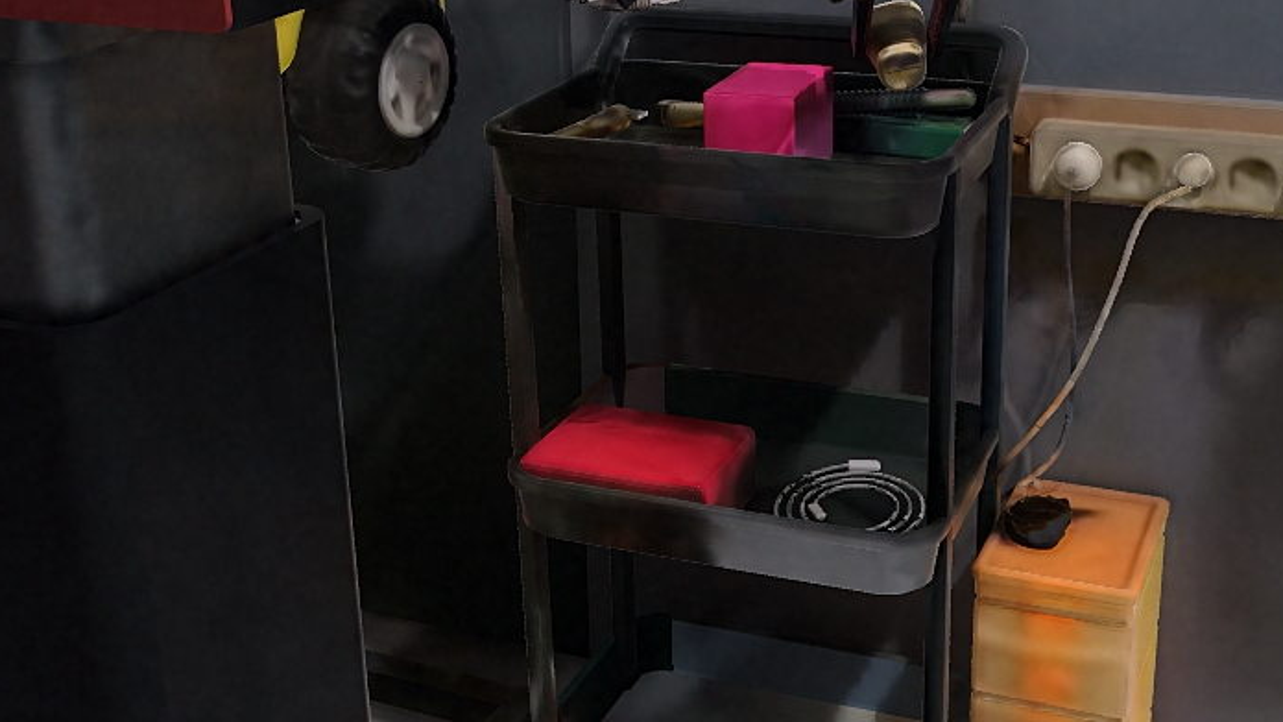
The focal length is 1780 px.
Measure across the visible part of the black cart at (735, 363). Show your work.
Physical size ≈ 41.3 cm
Edges: (507, 363), (1004, 363)
Size in the image = 1004 - 507 = 497 px
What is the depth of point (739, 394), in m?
1.63
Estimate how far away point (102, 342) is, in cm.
61.6
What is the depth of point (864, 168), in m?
1.24
